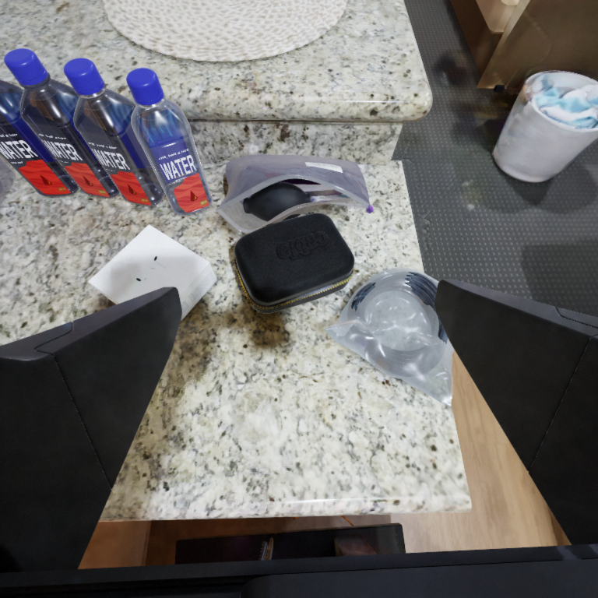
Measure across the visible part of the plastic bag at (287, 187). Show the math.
Physical size ≈ 18.7 cm
Edges: (225, 197), (362, 175)
Size in the image = sqrt((362 - 225)^2 + (197 - 175)^2) = 139 px
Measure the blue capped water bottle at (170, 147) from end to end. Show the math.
Physical size ≈ 14.7 cm
Edges: (150, 105), (202, 210)
Size in the image = sqrt((202 - 150)^2 + (210 - 105)^2) = 117 px
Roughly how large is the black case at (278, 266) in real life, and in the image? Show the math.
Physical size ≈ 13.5 cm
Edges: (239, 279), (347, 244)
Size in the image = sqrt((347 - 239)^2 + (279 - 244)^2) = 114 px
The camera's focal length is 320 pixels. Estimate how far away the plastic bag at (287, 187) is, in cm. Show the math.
Distance from the camera = focal length * physical size / size in the image = 320 * 18.7 / 139 = 43.1 cm
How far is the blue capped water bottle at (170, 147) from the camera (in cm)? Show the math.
Distance from the camera = focal length * physical size / size in the image = 320 * 14.7 / 117 = 40.2 cm
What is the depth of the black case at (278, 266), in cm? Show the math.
Distance from the camera = focal length * physical size / size in the image = 320 * 13.5 / 114 = 37.9 cm
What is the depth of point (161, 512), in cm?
32.2
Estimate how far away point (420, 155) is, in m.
1.729
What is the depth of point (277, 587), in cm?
2.4
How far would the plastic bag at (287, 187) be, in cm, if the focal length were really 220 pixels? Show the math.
Distance from the camera = focal length * physical size / size in the image = 220 * 18.7 / 139 = 29.6 cm
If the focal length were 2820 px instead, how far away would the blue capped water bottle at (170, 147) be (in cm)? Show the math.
Distance from the camera = focal length * physical size / size in the image = 2820 * 14.7 / 117 = 354.3 cm
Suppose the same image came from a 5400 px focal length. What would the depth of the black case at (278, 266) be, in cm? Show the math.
Distance from the camera = focal length * physical size / size in the image = 5400 * 13.5 / 114 = 639.5 cm
